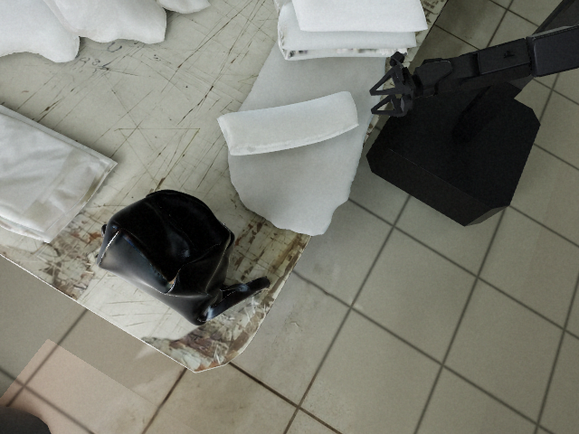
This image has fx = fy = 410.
[request] Between pixel (x=99, y=180) and the black leather backpack @ (x=173, y=235), which is nearer the lens?
[reply] black leather backpack @ (x=173, y=235)
[request] Which is nearer in depth, pixel (x=120, y=260) or pixel (x=336, y=26)?
[reply] pixel (x=120, y=260)
[request] quick q: pixel (x=475, y=160) farther from cam than pixel (x=407, y=33)? Reply YES or NO.
[reply] YES
[request] Can you tell how far pixel (x=184, y=48) is from the camera? Give it in millimetres. Digits only.
[reply] 1101
